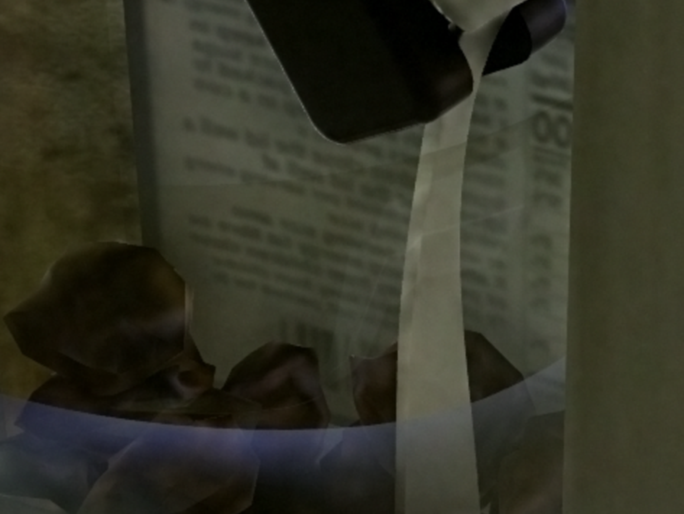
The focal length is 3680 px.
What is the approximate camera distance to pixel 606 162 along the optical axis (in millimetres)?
212

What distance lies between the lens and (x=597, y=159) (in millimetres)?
214

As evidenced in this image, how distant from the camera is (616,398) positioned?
0.219 meters

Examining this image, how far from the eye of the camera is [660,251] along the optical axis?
0.205 m

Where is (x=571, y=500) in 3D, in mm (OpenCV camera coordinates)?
(15, 16, 239)

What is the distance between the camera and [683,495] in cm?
21.2

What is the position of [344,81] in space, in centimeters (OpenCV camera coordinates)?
(0.0, -1.7, 36.6)

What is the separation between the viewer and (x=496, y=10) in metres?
0.349

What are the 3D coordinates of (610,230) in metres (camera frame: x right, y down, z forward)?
(0.016, -0.002, 0.214)

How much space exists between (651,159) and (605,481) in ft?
0.099

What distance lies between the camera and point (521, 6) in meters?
0.364

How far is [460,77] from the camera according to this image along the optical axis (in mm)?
360

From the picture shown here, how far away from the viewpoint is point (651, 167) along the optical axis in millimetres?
203
